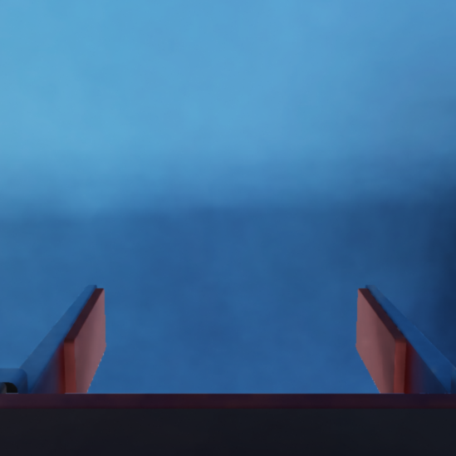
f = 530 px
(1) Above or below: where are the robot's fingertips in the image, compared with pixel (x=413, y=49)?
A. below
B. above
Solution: A. below
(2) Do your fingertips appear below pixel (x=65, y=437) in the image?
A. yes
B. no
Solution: B. no
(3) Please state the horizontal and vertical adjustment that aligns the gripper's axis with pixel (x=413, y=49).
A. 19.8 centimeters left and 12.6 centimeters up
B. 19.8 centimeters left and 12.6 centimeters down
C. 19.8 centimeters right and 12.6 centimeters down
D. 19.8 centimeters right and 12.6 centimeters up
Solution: D. 19.8 centimeters right and 12.6 centimeters up
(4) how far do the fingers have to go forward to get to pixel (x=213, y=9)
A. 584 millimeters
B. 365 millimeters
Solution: B. 365 millimeters
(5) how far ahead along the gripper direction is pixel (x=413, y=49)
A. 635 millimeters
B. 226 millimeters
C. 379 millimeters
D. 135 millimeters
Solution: C. 379 millimeters
